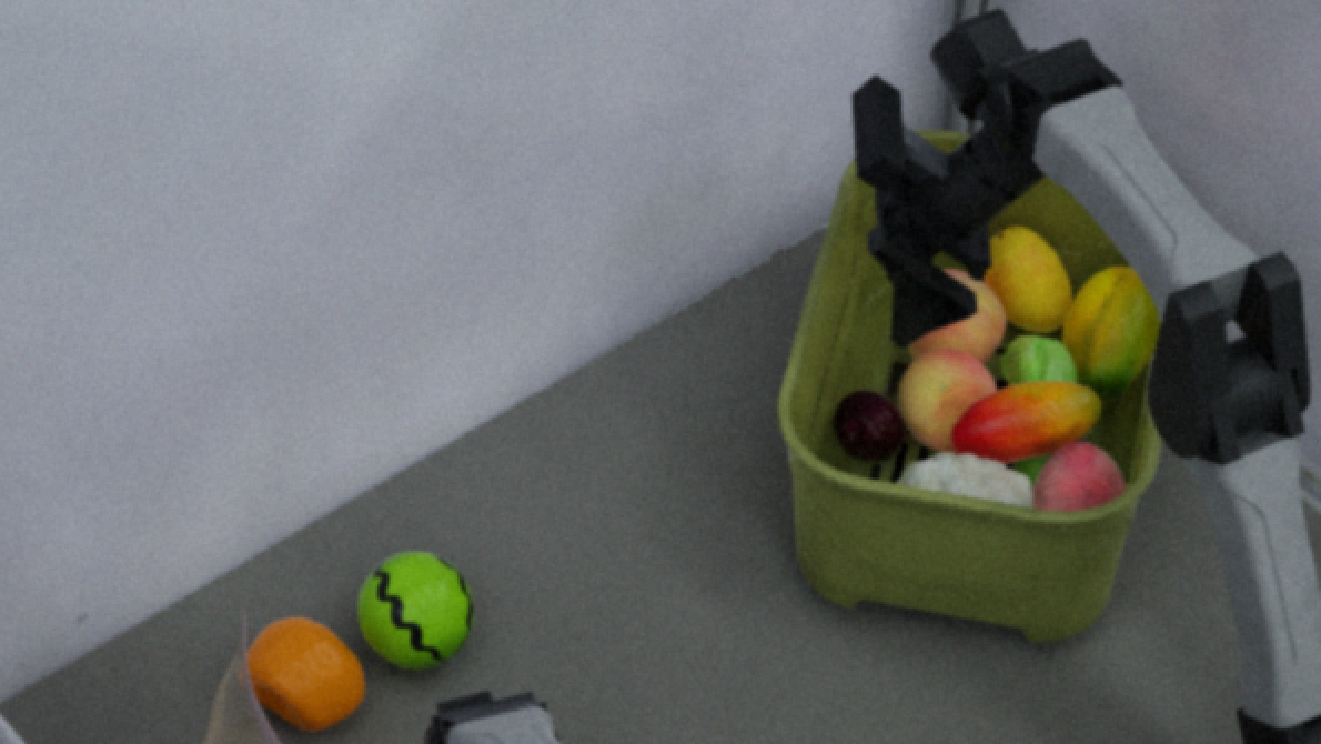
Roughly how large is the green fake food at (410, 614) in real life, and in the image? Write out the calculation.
Real size ≈ 8.3 cm
Edge pixels: (375, 650), (457, 568)
Apparent size = √((457 - 375)² + (650 - 568)²) = 116 px
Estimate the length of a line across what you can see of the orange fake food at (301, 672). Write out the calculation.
Real size ≈ 8.6 cm
Edge pixels: (261, 632), (345, 716)
Apparent size = √((345 - 261)² + (716 - 632)²) = 119 px
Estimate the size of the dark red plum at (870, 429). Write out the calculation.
Real size ≈ 6.0 cm
Edge pixels: (841, 400), (896, 455)
Apparent size = √((896 - 841)² + (455 - 400)²) = 78 px
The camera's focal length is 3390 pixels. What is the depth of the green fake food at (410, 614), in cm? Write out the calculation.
Depth = focal length × real size / apparent size = 3390 × 8.3 / 116 = 242.6 cm
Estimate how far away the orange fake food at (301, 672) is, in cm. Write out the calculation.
Depth = focal length × real size / apparent size = 3390 × 8.6 / 119 = 245.0 cm
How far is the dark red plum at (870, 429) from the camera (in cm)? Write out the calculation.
Depth = focal length × real size / apparent size = 3390 × 6.0 / 78 = 260.8 cm
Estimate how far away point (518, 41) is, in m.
2.446
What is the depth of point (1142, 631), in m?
2.550
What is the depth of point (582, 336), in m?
2.718
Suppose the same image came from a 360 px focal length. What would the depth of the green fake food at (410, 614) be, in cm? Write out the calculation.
Depth = focal length × real size / apparent size = 360 × 8.3 / 116 = 25.8 cm
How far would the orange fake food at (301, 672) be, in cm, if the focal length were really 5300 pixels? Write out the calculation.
Depth = focal length × real size / apparent size = 5300 × 8.6 / 119 = 383.0 cm
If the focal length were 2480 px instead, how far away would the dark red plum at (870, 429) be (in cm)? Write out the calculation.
Depth = focal length × real size / apparent size = 2480 × 6.0 / 78 = 190.8 cm
